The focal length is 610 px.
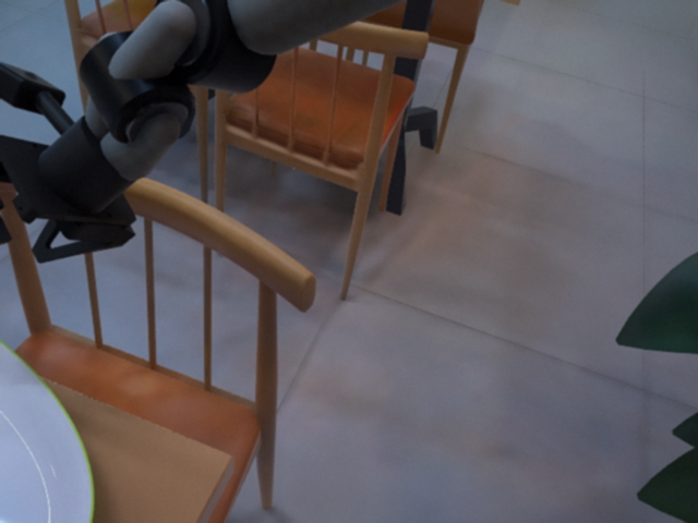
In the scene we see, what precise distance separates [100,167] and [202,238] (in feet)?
0.881

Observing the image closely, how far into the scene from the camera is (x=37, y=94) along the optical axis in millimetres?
456

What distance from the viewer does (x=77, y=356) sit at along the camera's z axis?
2.899 feet

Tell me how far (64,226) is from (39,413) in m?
0.149

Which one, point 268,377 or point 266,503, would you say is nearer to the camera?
point 268,377

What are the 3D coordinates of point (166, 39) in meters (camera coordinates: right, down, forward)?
(-0.106, -0.129, 0.355)

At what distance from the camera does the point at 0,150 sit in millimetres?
409

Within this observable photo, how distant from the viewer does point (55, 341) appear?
2.936ft

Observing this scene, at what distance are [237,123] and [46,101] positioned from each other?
3.084ft

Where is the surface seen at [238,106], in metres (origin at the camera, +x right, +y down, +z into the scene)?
(-0.250, -0.352, 1.381)

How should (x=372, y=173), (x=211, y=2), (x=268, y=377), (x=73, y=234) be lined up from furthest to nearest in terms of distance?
(x=372, y=173) > (x=268, y=377) > (x=73, y=234) > (x=211, y=2)

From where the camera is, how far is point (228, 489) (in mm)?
802

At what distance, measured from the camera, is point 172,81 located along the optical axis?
1.243 ft

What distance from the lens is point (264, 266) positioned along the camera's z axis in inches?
25.10

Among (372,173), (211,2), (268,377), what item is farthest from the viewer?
(372,173)

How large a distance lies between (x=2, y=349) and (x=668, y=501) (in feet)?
2.022

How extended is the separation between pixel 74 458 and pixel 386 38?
90.8 centimetres

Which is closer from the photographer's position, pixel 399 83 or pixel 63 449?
pixel 63 449

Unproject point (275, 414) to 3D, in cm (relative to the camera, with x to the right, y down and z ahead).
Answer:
(-10.5, 21.8, 86.9)

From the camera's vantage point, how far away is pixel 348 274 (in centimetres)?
154.1

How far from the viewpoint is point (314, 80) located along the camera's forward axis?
1.500 metres

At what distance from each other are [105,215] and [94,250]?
61 millimetres

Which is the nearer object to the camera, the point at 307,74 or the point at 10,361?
the point at 10,361
